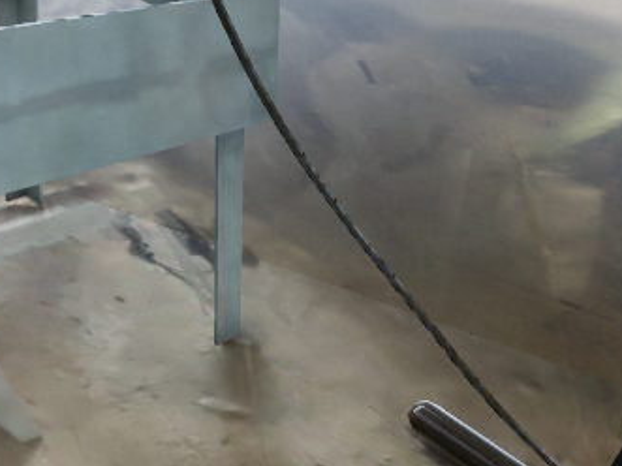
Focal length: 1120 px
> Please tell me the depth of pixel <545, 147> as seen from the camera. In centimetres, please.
~175.1 centimetres
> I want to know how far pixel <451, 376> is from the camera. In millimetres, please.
~1143 millimetres
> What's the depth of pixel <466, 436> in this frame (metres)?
~1.002 metres
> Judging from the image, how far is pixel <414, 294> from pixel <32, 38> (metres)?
~0.619 metres
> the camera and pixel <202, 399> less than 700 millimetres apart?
no
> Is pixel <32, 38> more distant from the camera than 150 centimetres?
no
